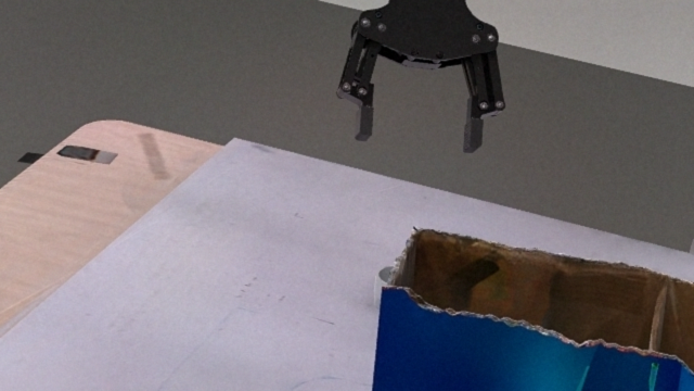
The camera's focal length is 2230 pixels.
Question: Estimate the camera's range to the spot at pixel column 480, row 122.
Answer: Looks like 1.39 m.

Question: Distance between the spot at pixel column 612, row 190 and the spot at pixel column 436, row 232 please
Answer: approx 2.01 m

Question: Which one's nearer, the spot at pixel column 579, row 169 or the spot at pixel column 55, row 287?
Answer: The spot at pixel column 55, row 287 is nearer.

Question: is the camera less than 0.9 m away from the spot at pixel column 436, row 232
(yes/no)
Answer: No.

